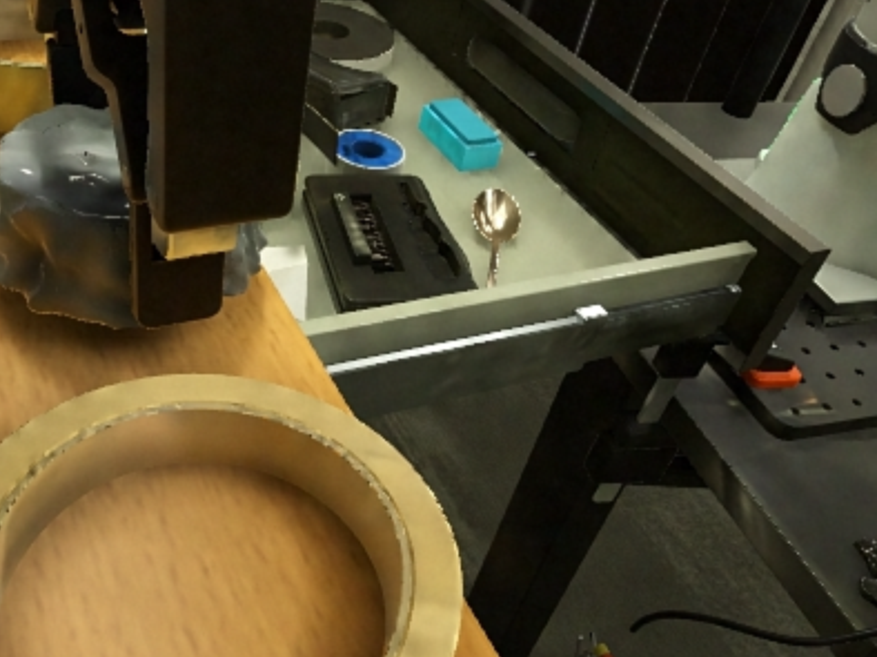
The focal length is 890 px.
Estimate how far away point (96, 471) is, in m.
0.196
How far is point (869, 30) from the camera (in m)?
0.593
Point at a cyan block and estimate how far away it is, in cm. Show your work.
Location: (455, 136)
Endpoints: (429, 103), (492, 166)
Size in pixels = √((492 - 429)² + (166 - 103)²) = 89 px
Physical size ≈ 6.8 cm
Depth = focal length × physical size / size in pixels = 890 × 6.8 / 89 = 68.0 cm
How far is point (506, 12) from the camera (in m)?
0.673
